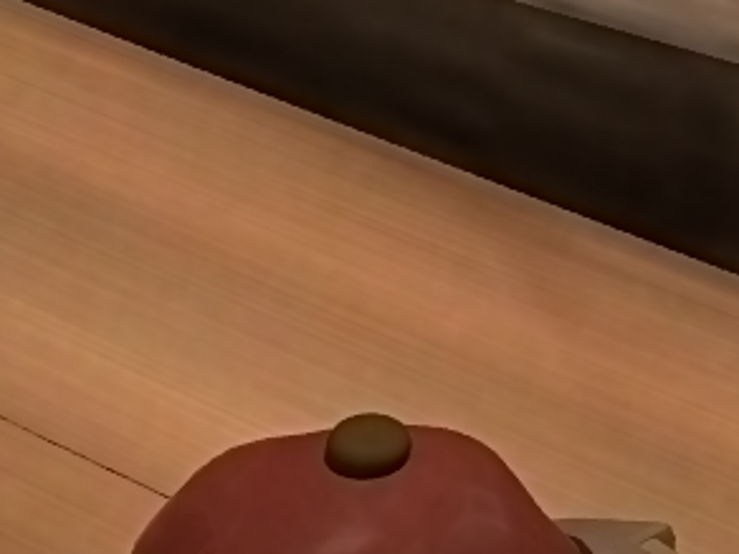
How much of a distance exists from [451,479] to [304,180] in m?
0.395

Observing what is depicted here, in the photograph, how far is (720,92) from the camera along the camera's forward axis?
2.174ft

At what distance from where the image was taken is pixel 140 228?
52.7 centimetres

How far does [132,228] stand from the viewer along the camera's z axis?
52.7 cm

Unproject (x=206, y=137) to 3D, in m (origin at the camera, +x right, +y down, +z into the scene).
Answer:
(-0.050, -0.042, 0.555)

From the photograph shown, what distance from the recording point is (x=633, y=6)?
67.5cm

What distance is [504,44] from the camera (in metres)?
0.687

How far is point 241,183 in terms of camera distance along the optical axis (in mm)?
542

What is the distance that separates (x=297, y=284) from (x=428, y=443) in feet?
1.183

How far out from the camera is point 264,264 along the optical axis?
519mm

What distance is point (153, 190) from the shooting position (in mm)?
539

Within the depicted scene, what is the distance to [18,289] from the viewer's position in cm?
50.9

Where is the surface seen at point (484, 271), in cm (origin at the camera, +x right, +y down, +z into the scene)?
(3.3, -0.1, 52.0)

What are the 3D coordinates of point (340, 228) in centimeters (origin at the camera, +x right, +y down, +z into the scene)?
(-0.9, -1.4, 53.0)
